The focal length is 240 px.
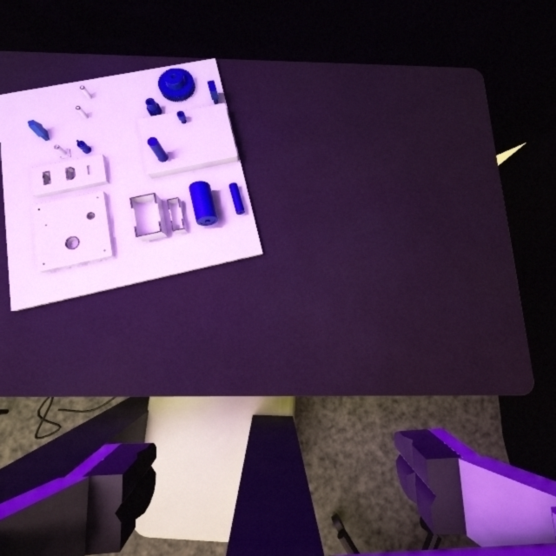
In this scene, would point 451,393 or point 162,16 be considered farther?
point 162,16

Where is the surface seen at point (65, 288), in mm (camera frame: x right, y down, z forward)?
(-323, 17, 361)

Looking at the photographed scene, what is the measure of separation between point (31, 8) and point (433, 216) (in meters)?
1.162

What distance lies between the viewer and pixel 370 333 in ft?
1.213

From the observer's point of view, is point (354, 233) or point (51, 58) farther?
point (51, 58)

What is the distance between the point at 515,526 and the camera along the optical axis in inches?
2.04

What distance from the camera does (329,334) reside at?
36.8 cm

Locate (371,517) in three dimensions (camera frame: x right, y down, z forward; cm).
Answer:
(38.5, 98.8, 97.8)

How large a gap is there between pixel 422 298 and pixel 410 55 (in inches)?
34.52

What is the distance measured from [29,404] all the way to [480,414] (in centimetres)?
196.7

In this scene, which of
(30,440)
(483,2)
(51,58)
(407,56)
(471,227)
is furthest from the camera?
(30,440)

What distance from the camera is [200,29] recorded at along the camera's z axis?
0.703 meters

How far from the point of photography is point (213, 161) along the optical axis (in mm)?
390

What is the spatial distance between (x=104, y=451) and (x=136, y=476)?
0.043ft

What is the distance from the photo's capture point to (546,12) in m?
0.667

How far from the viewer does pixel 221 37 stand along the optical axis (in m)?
0.728

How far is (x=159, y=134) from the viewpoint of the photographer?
0.395 m
